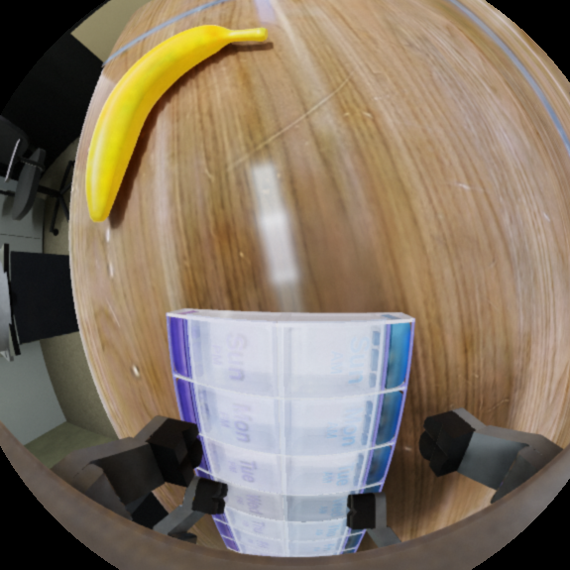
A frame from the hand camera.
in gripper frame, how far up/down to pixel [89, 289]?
up 4.6 centimeters
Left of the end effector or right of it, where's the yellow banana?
left
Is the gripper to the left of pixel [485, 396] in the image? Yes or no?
yes
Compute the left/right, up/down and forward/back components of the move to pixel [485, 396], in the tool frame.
right 11.1 centimeters, then down 1.8 centimeters, then forward 3.3 centimeters
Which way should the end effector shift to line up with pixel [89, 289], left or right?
left
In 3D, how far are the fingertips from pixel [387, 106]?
approximately 16.6 centimeters
